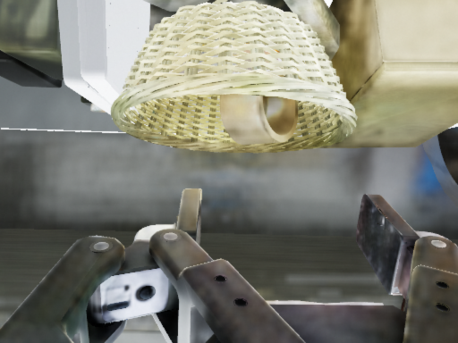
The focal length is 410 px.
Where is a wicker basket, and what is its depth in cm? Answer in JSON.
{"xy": [301, 42], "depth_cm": 22.8}
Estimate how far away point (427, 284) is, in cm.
9.4
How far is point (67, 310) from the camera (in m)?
0.086
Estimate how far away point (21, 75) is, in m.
0.349
